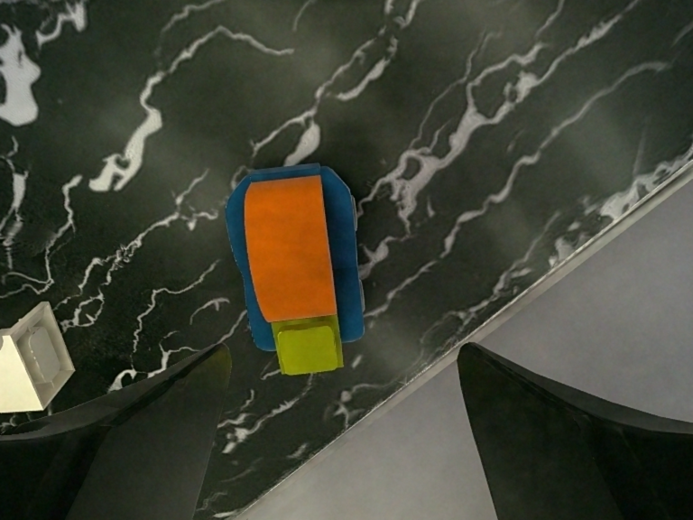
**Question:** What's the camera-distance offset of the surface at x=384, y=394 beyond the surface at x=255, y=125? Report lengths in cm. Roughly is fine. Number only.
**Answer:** 8

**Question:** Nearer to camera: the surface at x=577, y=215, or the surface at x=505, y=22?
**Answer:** surface at x=505, y=22

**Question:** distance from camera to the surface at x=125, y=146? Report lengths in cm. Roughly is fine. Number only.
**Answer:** 20

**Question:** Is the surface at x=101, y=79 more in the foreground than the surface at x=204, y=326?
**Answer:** yes

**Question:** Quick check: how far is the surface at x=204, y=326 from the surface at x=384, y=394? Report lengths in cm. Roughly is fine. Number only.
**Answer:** 12

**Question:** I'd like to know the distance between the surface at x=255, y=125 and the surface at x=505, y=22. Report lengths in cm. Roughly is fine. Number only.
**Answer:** 12

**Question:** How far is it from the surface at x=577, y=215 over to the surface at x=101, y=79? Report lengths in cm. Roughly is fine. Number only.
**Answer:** 25

